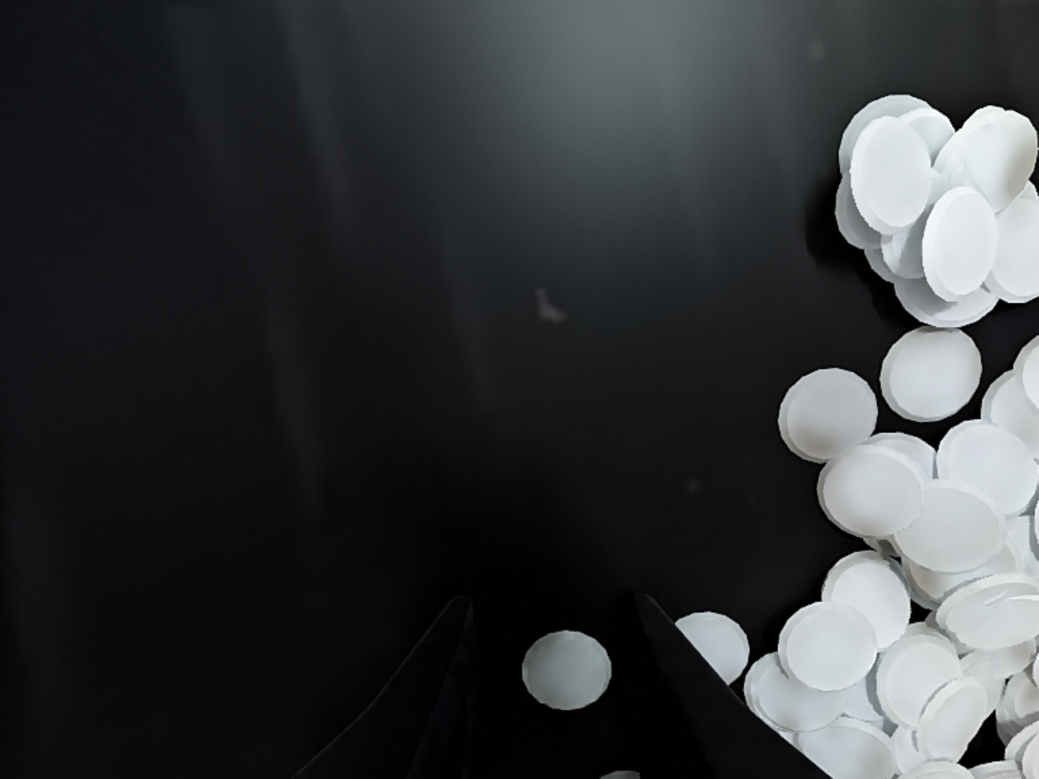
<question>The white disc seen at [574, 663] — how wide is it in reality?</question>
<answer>1.6 cm</answer>
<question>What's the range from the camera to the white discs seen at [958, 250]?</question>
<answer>8.9 cm</answer>
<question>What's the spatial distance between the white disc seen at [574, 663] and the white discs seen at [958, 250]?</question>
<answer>8.8 cm</answer>
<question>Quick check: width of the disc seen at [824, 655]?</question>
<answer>1.6 cm</answer>
